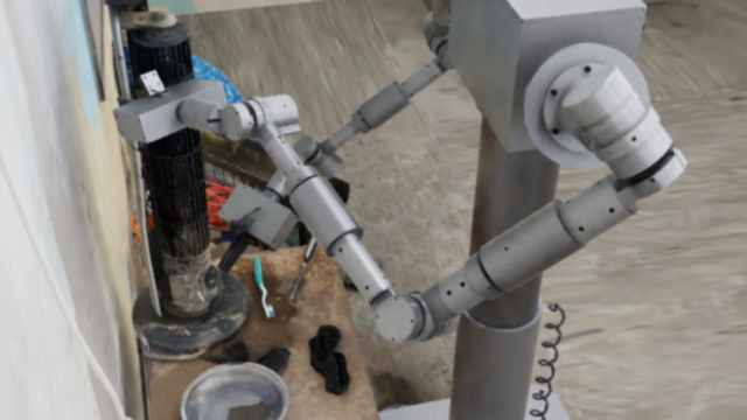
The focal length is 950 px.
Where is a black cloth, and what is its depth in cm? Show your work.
Pixel: (333, 372)
Endpoints: (310, 365), (345, 357)
Apparent span = √((345 − 310)² + (365 − 357)²) = 36 px
Real span ≈ 6.7 cm
Depth = focal length × real span / apparent span = 950 × 6.7 / 36 = 176.8 cm
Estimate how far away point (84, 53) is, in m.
2.003
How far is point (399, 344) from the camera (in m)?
2.860
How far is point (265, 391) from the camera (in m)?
1.733
